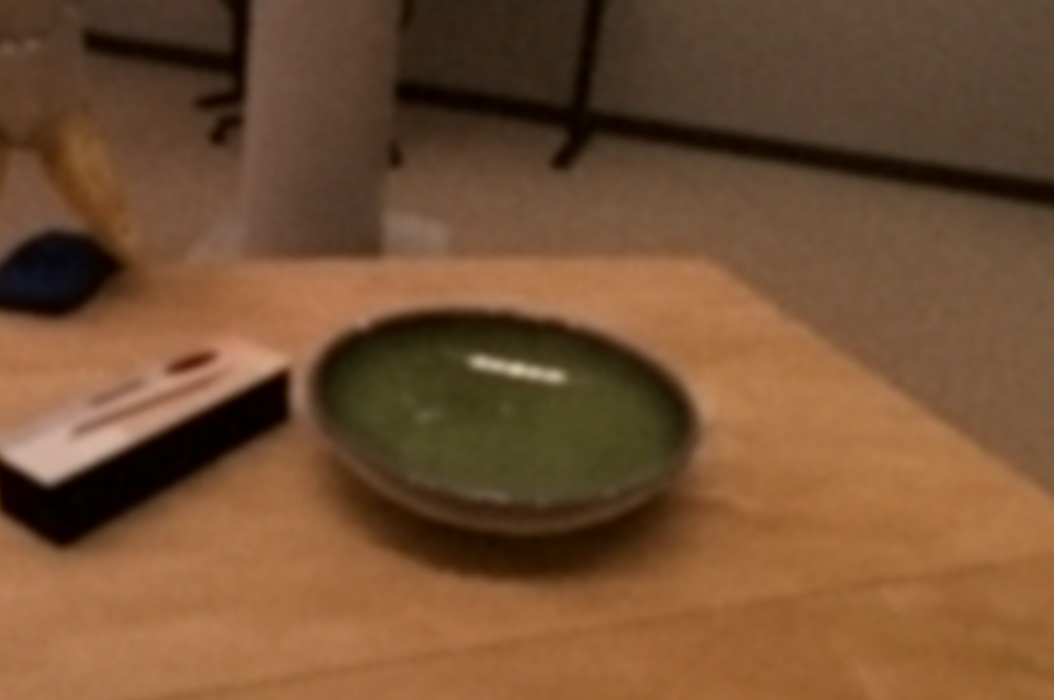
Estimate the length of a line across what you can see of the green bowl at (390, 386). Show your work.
Real span ≈ 19.9 cm
Opposite edges: (308, 403), (700, 435)
Apparent span = sqrt((700 - 308)^2 + (435 - 403)^2) = 393 px
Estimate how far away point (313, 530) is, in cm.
40.7
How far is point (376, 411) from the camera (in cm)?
48.0
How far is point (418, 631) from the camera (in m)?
0.36
